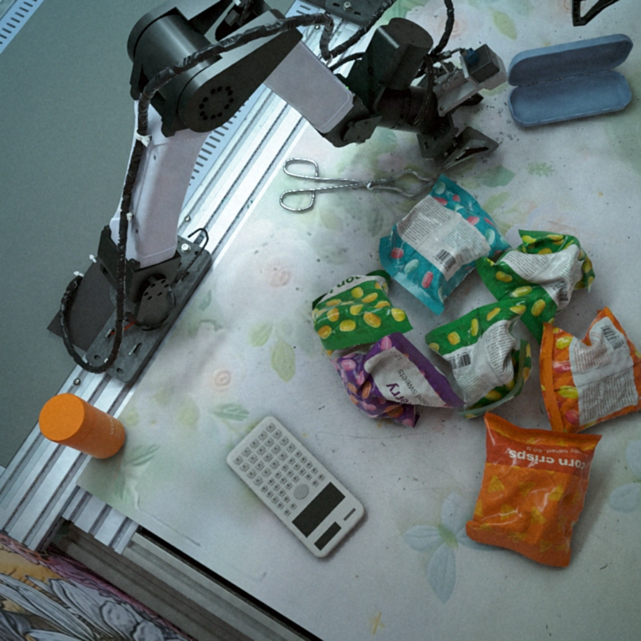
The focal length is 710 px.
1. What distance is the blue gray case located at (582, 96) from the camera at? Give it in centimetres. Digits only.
96.8
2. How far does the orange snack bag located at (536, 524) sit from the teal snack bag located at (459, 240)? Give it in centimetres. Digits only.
33.7
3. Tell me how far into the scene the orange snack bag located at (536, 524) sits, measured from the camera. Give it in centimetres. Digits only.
76.0
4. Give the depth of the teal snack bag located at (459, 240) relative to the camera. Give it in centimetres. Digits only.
85.4
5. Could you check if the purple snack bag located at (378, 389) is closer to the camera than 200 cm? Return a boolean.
true
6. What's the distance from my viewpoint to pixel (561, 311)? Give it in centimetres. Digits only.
88.0
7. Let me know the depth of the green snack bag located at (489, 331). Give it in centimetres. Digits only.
79.3
